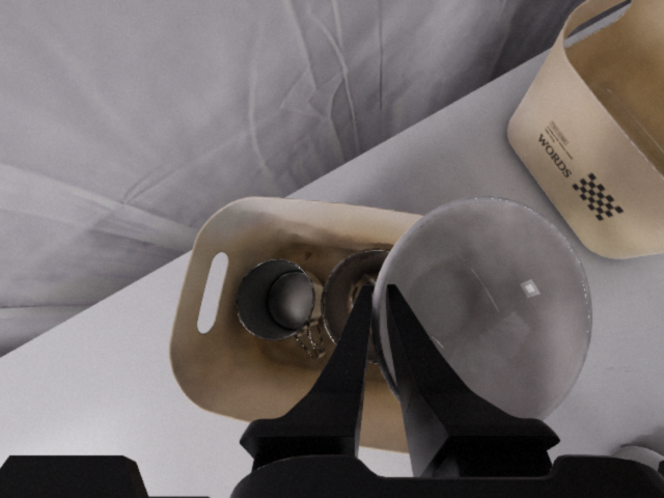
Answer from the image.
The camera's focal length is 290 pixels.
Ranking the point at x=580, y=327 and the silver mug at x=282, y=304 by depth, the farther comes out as the silver mug at x=282, y=304.
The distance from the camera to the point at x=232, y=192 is 48.5 centimeters.
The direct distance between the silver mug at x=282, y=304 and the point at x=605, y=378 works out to 38.9 centimeters.
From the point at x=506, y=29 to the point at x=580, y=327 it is 47.4 centimeters.
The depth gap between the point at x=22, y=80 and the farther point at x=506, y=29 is 17.7 centimeters.
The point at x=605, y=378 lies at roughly 30.5 centimeters from the camera.
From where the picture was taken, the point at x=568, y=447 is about 30.0 centimeters away.
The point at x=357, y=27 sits 31.5 centimeters from the camera.
